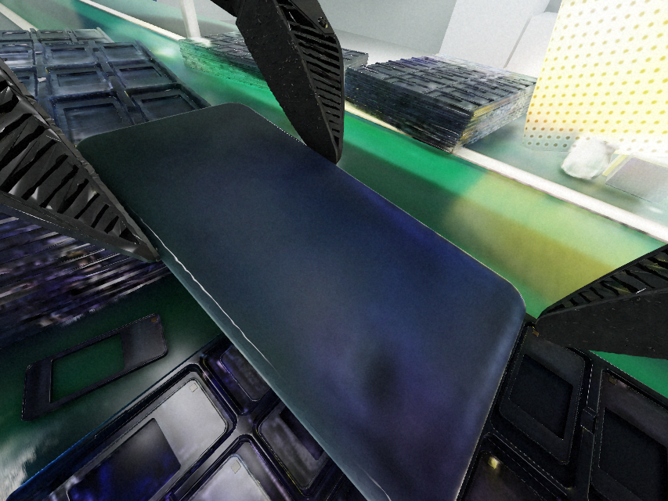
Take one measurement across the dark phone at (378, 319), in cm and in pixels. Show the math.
Physical size: about 15.5 cm
Edge pixels: (198, 109), (479, 437)
Size in pixels = sqrt((479 - 198)^2 + (437 - 109)^2) = 432 px
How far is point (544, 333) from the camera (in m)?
0.088
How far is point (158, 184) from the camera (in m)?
0.088
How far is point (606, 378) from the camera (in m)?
0.233
